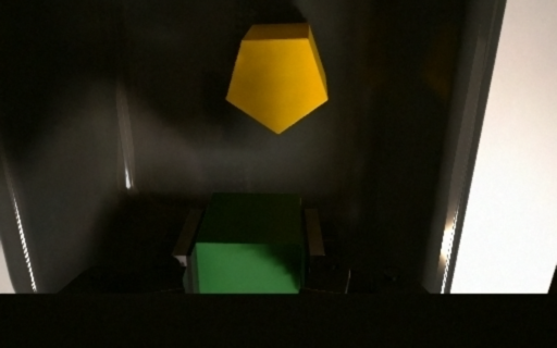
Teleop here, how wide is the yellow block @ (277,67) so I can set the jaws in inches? 1.5 inches
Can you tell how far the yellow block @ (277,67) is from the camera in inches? 7.6 inches
